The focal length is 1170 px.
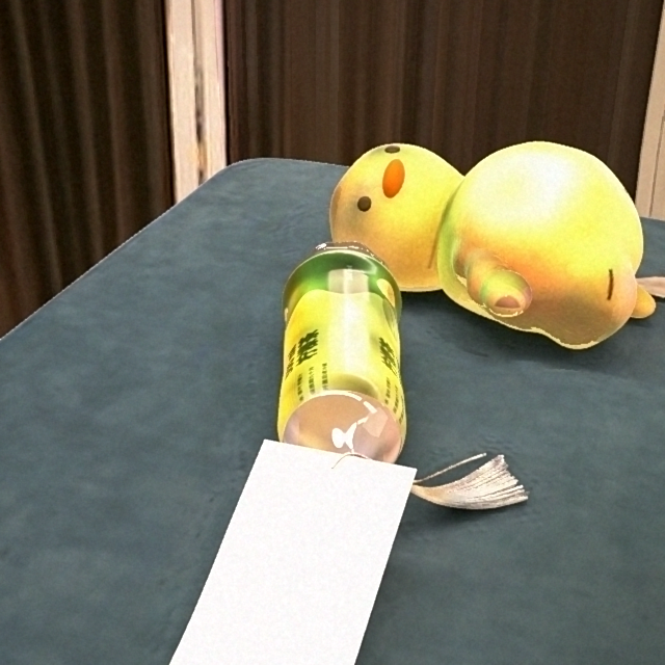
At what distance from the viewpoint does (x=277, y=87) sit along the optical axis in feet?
4.22

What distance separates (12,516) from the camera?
0.55 meters

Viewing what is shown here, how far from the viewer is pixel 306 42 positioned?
127.1cm

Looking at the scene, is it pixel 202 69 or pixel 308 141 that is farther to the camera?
pixel 308 141

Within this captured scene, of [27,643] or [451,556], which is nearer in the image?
[27,643]

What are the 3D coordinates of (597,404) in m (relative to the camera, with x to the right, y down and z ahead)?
(0.147, 0.040, 0.648)

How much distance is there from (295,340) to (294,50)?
0.74 metres

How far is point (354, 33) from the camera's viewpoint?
50.62 inches

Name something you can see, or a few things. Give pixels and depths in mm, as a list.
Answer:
- yellow plush toy [520,242]: 657 mm
- white bookmark [331,540]: 481 mm

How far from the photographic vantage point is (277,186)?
2.986 feet

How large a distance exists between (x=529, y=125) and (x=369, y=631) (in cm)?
102.5

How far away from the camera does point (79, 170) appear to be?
48.68 inches

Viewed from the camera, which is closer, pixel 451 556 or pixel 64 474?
pixel 451 556

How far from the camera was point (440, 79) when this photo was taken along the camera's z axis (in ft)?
4.43

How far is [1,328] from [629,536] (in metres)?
0.89

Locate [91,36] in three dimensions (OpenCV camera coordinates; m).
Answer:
(-0.242, -0.298, 1.178)

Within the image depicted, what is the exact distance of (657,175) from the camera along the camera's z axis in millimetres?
1501

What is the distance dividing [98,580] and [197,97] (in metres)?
0.82
